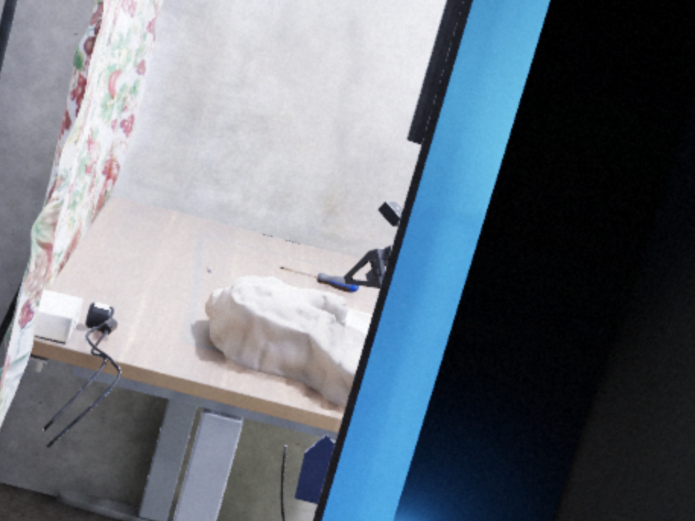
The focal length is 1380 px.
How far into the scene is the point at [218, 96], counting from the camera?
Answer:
11.8 feet
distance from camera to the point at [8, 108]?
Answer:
11.7 feet
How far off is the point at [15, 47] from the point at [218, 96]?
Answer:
1.8 feet
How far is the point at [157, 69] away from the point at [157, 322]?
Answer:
4.1 feet
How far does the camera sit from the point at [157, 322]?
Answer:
8.1 feet
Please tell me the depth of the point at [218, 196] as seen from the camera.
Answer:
11.9 feet
